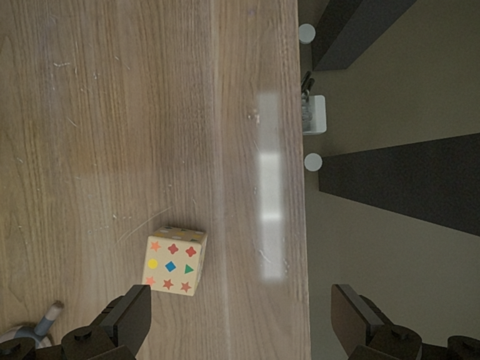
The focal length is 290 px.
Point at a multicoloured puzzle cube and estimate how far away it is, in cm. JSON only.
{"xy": [183, 259], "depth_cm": 30.6}
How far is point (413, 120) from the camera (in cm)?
121.3
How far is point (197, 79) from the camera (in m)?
0.36
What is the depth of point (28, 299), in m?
0.37
